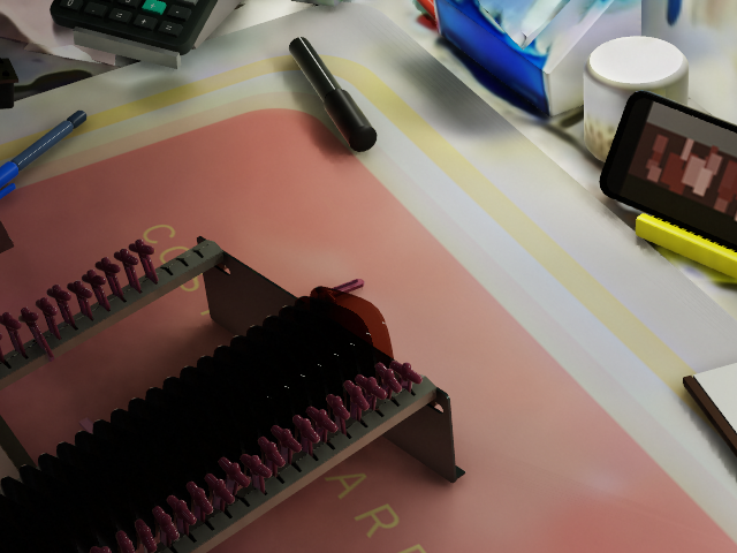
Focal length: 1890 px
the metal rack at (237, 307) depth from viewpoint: 1043 millimeters
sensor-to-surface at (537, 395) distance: 1002 millimeters
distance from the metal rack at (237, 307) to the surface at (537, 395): 173 millimeters
